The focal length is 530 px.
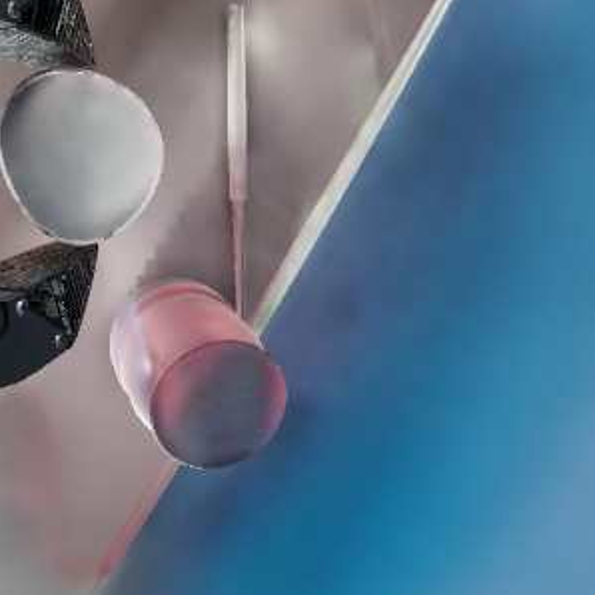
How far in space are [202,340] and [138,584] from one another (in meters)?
0.180

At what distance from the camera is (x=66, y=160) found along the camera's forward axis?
0.486ft

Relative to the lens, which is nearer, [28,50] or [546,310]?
[28,50]

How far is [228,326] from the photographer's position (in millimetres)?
227

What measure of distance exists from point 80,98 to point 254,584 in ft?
0.676

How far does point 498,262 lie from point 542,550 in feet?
0.354

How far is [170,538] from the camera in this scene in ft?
0.912

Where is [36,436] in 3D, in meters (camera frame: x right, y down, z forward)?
(-0.148, 0.082, 0.270)

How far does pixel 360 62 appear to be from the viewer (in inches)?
11.83

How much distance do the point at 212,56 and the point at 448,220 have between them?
15.1 centimetres

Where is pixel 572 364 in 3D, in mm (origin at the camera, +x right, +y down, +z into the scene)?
(87, 22, 152)

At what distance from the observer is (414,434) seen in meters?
0.189

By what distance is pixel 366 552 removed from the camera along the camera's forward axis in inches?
7.00

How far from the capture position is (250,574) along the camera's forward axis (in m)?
0.216

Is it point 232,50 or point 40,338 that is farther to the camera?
point 232,50

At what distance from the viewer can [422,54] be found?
31.1 centimetres

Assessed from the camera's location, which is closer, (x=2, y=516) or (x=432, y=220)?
(x=432, y=220)

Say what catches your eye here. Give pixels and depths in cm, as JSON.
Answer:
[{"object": "pinkish red container", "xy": [214, 388], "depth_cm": 21.0}, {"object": "thin white cylinder", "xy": [234, 122], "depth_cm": 26.8}]
